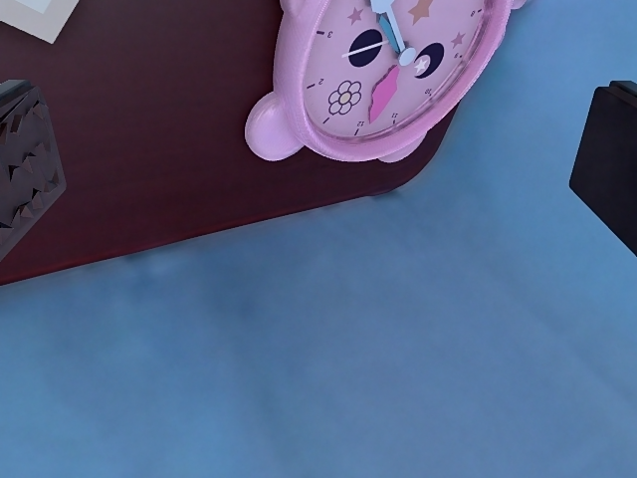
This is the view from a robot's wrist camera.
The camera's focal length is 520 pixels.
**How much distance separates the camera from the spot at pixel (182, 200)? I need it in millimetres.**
~347 mm.

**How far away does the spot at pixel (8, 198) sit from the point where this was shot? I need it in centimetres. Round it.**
~8 cm.

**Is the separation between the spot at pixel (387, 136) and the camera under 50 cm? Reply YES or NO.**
YES.

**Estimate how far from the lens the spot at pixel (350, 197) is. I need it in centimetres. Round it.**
~45 cm.

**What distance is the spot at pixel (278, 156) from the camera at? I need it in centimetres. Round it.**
~35 cm.

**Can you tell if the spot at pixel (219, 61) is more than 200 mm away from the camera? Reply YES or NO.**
YES.

